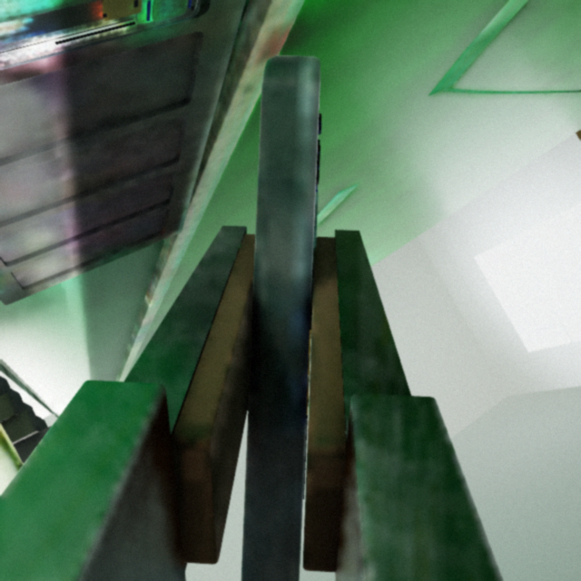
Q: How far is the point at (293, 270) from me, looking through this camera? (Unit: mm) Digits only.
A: 67
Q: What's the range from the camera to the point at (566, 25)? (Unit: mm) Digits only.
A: 769
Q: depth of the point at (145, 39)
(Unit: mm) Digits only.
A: 320
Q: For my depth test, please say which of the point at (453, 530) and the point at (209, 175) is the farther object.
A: point at (209, 175)
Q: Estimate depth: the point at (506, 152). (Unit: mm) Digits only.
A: 1761
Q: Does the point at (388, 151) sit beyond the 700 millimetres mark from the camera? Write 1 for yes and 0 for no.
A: 1
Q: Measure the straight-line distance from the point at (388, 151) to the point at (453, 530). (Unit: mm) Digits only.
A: 948
